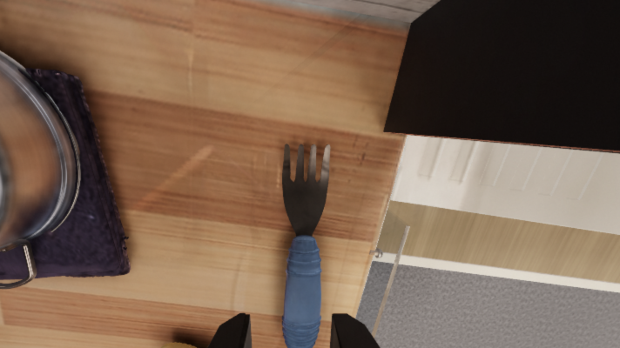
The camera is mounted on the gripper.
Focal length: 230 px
Between the point at x=308, y=264 and the white kitchen furniture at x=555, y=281, the closer to the fingers is the point at x=308, y=264.
Between the violet cloth at x=77, y=240 and the fork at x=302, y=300, the closer to the fingers is the fork.
Between the point at x=134, y=73 and the point at x=189, y=258, the closer to the fingers is the point at x=189, y=258.
The up/down move of the end effector in its own frame that lines it up with the silver pot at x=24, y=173 is 66 mm up.
The off-center distance of the silver pot from the gripper centerline is 104 mm to the left.
